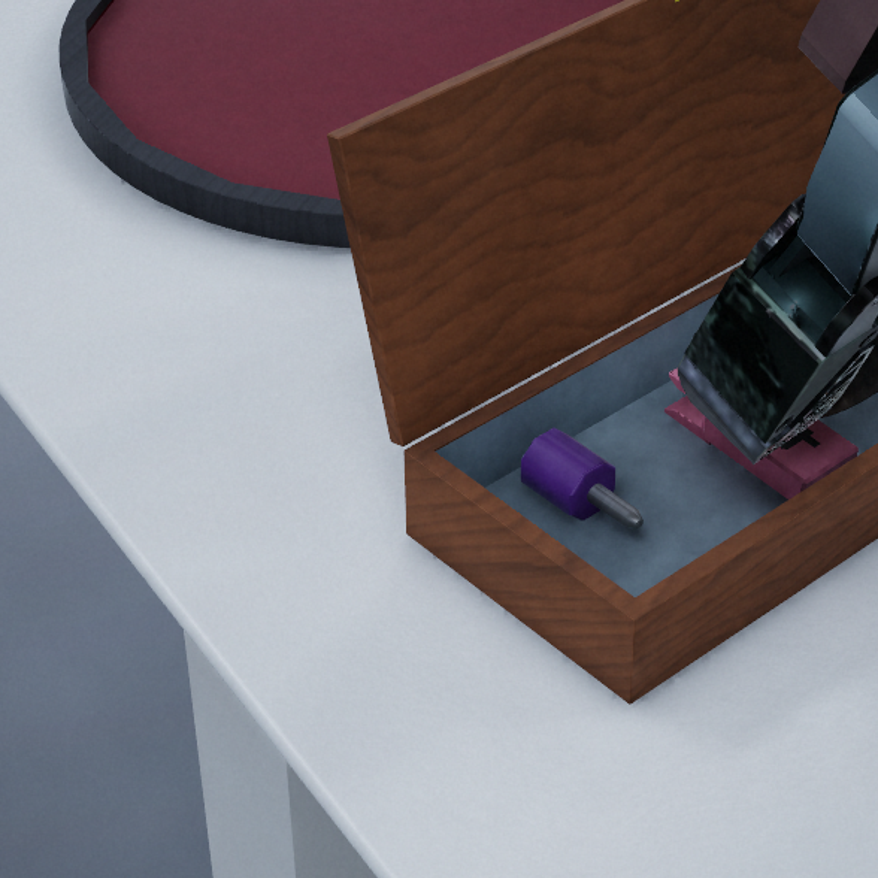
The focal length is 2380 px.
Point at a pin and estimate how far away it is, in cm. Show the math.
Pixel: (581, 486)
Edge pixels: (566, 513), (603, 458)
Apparent span = sqrt((603 - 566)^2 + (513 - 458)^2) = 66 px
True span: about 1.5 cm
Distance from the camera = focal length * true span / apparent span = 2380 * 1.5 / 66 = 54.1 cm
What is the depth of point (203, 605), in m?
0.544
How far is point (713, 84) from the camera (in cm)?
57.7
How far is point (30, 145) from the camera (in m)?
0.681
